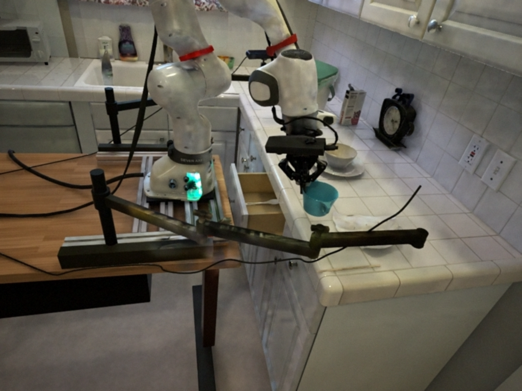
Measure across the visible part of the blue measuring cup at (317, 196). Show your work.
True size ≈ 10.3 cm
Endpoints: (307, 213), (326, 182)
Size in pixels = √((326 - 307)² + (213 - 182)²) = 36 px
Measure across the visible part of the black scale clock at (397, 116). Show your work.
True size ≈ 23.6 cm
Endpoints: (386, 146), (407, 93)
Size in pixels = √((407 - 386)² + (146 - 93)²) = 57 px
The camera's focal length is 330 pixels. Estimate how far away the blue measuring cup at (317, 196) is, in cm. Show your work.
Distance = focal length × true size / size in pixels = 330 × 10.3 / 36 = 94.4 cm
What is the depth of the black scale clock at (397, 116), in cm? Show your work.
Distance = focal length × true size / size in pixels = 330 × 23.6 / 57 = 136.6 cm
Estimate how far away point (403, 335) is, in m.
1.018
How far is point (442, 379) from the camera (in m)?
1.263
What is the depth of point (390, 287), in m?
0.805
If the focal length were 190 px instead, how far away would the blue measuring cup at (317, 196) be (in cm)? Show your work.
Distance = focal length × true size / size in pixels = 190 × 10.3 / 36 = 54.4 cm
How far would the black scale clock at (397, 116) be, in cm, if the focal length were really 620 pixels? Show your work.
Distance = focal length × true size / size in pixels = 620 × 23.6 / 57 = 256.7 cm
